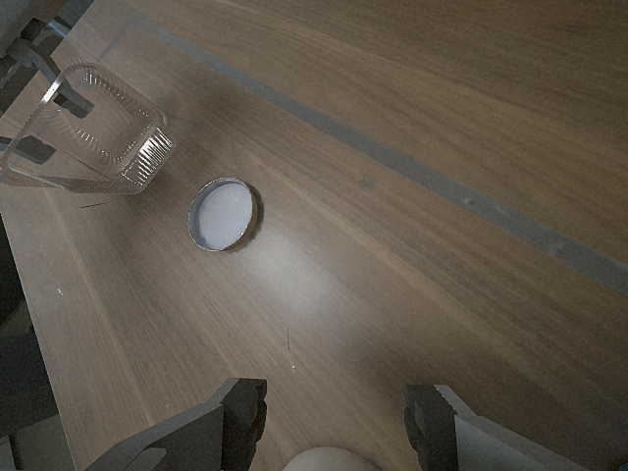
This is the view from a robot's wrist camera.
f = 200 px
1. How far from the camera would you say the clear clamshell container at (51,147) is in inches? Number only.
7.1
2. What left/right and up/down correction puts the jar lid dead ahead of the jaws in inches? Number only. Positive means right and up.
-5.4, +4.2
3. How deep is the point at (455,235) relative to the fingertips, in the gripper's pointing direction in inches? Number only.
3.6
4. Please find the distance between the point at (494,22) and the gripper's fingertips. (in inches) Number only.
13.4
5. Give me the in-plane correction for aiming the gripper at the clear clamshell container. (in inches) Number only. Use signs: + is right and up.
-9.7, +6.0
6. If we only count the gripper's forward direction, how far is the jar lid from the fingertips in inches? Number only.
5.6
